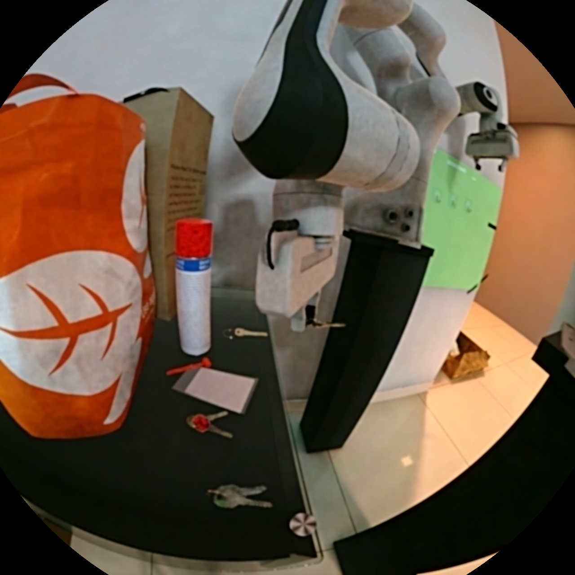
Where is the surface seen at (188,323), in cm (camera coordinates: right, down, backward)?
(-14.3, 5.2, -31.4)

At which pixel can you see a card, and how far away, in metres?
(218, 389), 0.284 metres

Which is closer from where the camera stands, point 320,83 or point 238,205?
point 320,83

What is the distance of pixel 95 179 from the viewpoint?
0.151 metres

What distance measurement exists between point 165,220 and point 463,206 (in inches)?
36.02

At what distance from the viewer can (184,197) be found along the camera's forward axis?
0.385 metres

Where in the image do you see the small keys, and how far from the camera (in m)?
[240,494], 0.156 m

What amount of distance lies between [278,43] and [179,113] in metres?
0.266

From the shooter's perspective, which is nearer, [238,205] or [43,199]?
[43,199]

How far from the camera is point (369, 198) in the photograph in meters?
0.414

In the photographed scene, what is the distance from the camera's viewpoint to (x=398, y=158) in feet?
0.523

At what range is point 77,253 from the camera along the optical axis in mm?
152

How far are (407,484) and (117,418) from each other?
94.0cm

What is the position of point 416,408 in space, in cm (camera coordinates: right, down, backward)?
(64.7, 60.6, -94.0)

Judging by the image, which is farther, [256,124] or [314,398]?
[314,398]

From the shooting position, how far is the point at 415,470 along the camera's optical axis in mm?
617

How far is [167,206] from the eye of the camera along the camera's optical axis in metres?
0.333

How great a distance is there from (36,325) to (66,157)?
0.458ft

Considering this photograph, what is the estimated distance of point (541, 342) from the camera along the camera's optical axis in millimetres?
88
